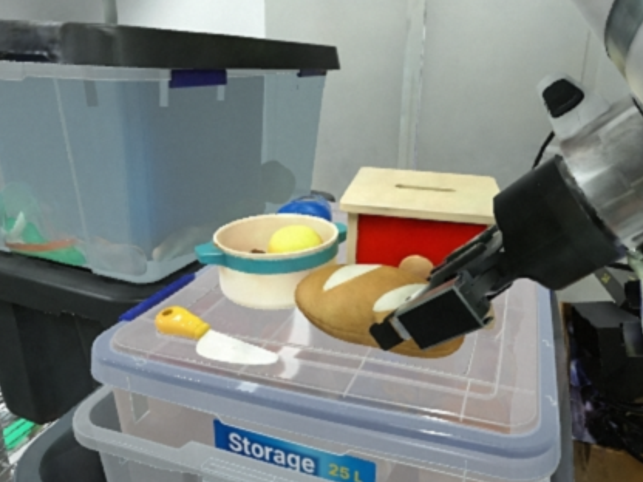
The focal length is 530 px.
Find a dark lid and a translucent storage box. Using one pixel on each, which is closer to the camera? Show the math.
Dark lid: pixel (254, 50), depth ~ 71.4 cm
Translucent storage box: pixel (96, 183), depth ~ 61.0 cm
Compare the depths: 61.0 < 71.4
Closer: translucent storage box
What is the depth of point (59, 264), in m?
0.705
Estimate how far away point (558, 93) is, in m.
0.341
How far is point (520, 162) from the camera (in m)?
1.470
